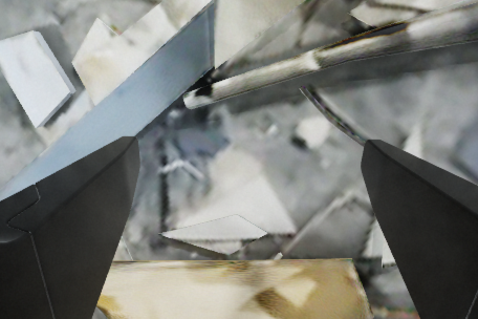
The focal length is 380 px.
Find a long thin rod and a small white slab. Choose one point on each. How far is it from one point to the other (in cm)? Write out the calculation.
Long thin rod: pixel (475, 15), depth ≈ 14.9 cm
Small white slab: pixel (20, 62), depth ≈ 16.7 cm
Difference in the image plane ≈ 19.2 cm
Depth difference = 16.7 − 14.9 = 1.8 cm
Distance = √(difference in the image plane² + depth difference²) = √(19.2² + 1.8²) = 19.3 cm
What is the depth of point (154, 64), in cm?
16.6
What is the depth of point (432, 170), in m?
0.087
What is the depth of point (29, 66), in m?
0.168
